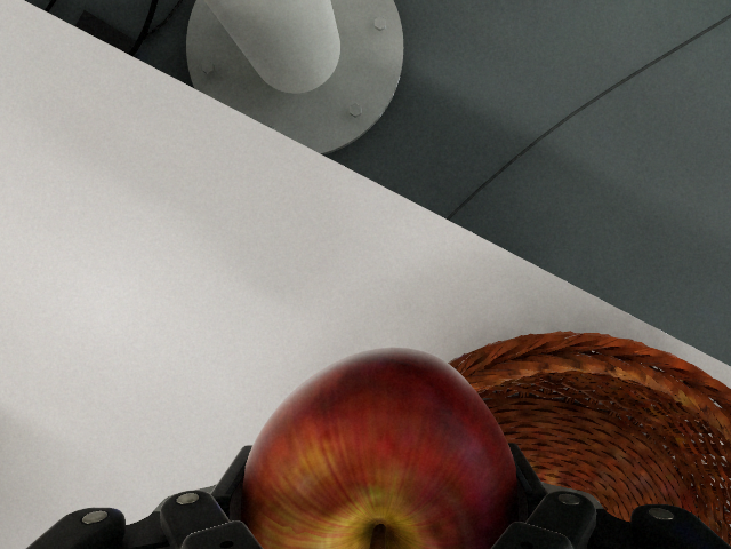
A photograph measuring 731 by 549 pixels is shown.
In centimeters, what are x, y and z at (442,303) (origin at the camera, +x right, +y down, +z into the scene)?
(4.3, 1.6, 29.4)

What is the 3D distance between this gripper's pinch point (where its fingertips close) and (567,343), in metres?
0.104

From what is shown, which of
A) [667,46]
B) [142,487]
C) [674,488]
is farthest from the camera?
[667,46]

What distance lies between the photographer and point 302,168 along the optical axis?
295 millimetres

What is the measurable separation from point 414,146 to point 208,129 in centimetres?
78.7

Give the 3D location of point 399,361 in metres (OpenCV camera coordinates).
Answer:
(0.009, 0.024, 0.147)

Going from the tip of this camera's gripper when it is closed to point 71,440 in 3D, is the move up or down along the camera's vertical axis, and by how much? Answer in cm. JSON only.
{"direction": "down", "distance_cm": 3.2}

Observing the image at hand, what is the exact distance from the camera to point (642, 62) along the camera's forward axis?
39.99 inches

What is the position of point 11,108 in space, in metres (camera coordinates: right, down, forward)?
(-0.195, -0.092, 0.302)

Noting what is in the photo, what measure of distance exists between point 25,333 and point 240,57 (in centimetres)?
85.9

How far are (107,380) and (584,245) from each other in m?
0.936

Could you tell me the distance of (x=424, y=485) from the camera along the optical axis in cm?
12.7

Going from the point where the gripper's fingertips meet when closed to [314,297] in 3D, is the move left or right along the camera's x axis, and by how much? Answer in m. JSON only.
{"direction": "left", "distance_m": 0.033}

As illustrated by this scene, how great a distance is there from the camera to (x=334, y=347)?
0.298 m

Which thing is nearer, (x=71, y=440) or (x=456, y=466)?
(x=456, y=466)

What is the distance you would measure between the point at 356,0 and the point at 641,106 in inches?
23.14

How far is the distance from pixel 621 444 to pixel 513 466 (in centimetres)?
18.2

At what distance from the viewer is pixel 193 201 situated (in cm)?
29.9

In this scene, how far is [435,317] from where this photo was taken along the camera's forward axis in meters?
0.295

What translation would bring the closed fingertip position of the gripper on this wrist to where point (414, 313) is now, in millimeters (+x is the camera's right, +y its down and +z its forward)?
(22, -40, 118)

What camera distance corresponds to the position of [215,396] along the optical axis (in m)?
0.302

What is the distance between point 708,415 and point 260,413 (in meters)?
0.222

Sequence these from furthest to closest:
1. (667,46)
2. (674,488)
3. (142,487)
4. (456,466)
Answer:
(667,46) → (142,487) → (674,488) → (456,466)

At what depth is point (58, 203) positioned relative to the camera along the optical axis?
303 mm

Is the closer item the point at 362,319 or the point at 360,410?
the point at 360,410

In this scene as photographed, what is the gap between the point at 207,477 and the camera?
30.4 centimetres
